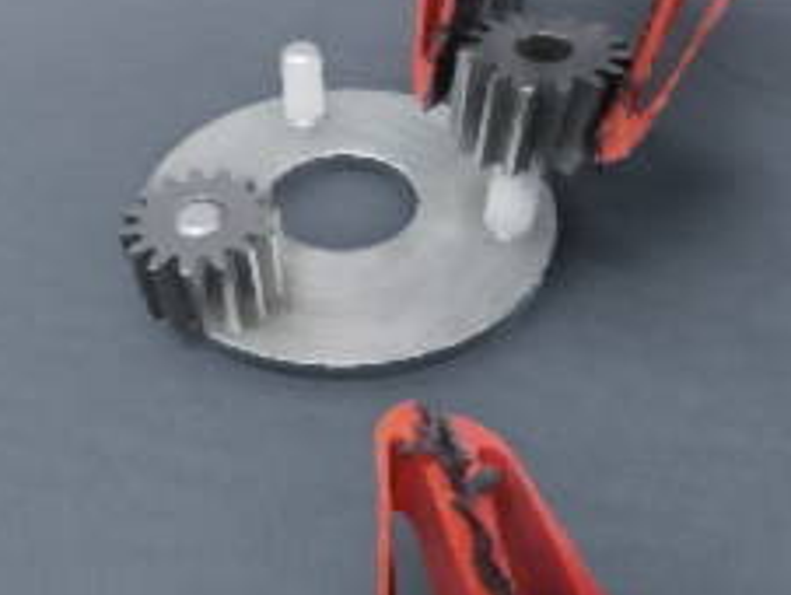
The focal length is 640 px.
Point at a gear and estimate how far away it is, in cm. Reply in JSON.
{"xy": [579, 71], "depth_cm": 15.2}
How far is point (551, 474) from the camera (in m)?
0.152
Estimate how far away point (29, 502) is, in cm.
15.4
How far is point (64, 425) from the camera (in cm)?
16.7
